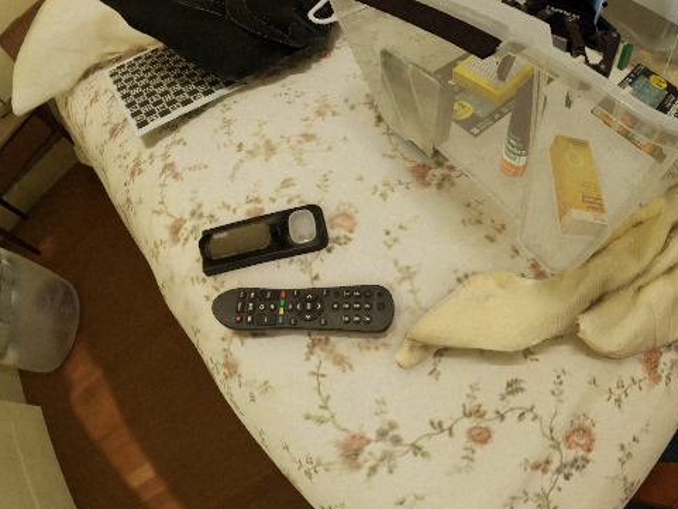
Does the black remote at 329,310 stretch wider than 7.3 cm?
No
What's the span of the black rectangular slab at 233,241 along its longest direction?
Approximately 14.8 cm
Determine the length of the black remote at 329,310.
Approximately 18.9 cm
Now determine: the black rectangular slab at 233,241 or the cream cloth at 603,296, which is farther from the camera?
The black rectangular slab
